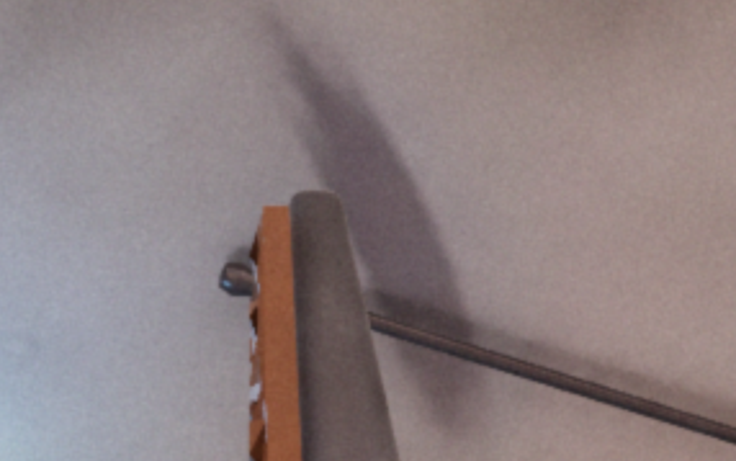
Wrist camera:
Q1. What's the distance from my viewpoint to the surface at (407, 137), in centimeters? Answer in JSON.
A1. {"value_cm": 13.3}

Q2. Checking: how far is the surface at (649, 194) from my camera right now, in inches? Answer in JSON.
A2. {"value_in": 5.5}

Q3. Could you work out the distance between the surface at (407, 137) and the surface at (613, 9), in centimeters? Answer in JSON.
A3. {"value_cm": 2.5}

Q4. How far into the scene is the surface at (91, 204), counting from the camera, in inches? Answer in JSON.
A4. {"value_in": 5.3}

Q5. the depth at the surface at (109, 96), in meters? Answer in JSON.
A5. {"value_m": 0.128}

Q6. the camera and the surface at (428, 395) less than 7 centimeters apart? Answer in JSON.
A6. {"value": false}

